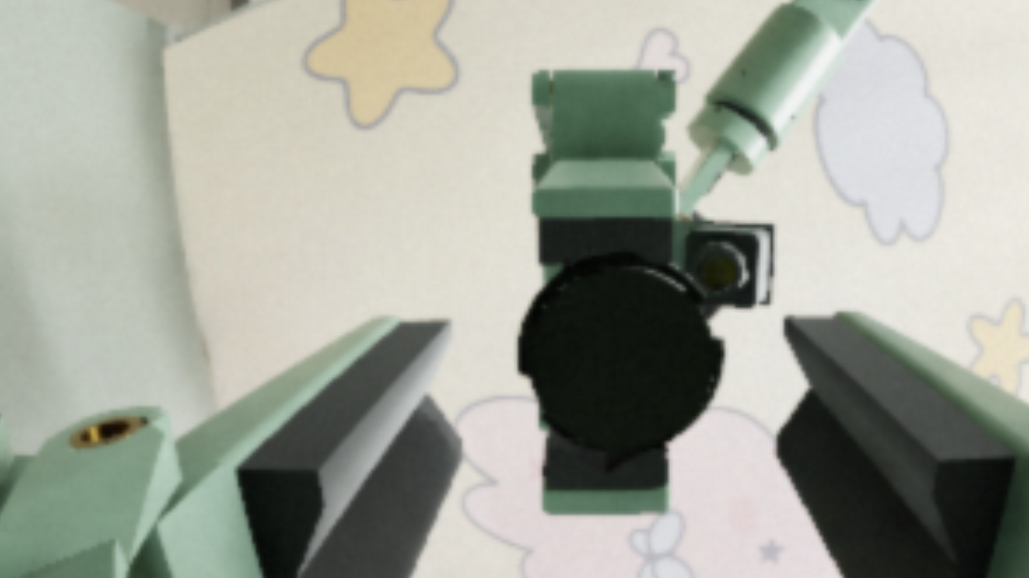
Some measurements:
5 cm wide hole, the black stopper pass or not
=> yes
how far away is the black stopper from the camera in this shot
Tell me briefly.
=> From the lens, the black stopper is about 10.9 cm away.
